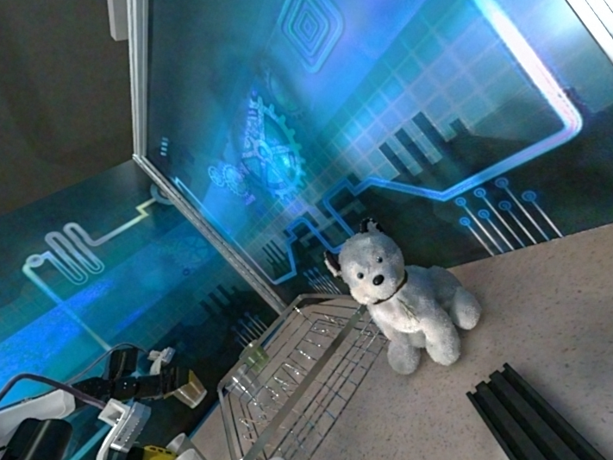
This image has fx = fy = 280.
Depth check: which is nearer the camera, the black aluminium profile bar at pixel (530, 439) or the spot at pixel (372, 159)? The black aluminium profile bar at pixel (530, 439).
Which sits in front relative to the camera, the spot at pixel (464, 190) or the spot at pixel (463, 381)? The spot at pixel (463, 381).
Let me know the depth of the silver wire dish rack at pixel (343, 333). Approx. 45.6 cm.
